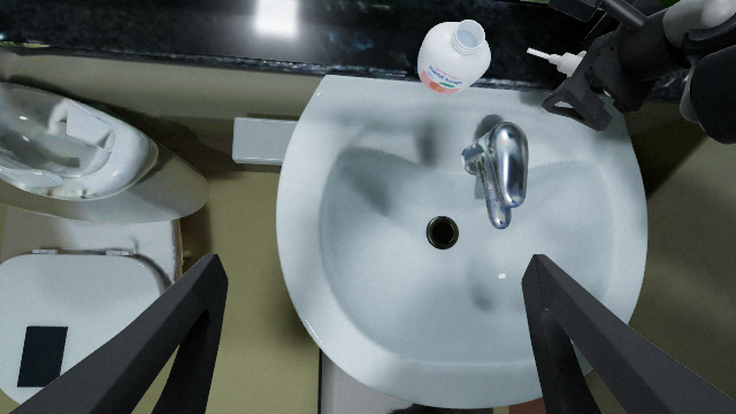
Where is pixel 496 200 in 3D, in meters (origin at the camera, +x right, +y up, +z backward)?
(0.176, 0.009, -0.536)

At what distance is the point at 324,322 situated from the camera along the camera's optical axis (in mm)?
549

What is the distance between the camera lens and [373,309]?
2.063 ft

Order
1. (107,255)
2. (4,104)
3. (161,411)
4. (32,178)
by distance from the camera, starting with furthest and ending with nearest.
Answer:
(107,255) > (4,104) > (32,178) > (161,411)

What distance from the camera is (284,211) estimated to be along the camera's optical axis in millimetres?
557

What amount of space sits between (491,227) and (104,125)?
676mm

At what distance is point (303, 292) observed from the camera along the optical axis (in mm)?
550

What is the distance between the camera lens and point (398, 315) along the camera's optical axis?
65.1cm

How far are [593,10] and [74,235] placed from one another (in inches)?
38.52

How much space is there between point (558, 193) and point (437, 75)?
36.2cm

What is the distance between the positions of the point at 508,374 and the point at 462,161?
1.065ft

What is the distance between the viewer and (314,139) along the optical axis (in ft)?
1.88

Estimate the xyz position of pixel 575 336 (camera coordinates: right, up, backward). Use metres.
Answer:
(0.048, -0.030, -0.090)

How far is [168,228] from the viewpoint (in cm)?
85.6

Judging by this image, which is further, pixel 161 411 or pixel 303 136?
pixel 303 136

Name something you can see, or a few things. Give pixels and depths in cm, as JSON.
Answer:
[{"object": "white soap bottle", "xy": [454, 51], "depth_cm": 44.8}, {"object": "flat black rectangle", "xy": [38, 355], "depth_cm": 75.2}]

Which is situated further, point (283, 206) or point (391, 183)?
point (391, 183)

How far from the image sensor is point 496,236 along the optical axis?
0.75m
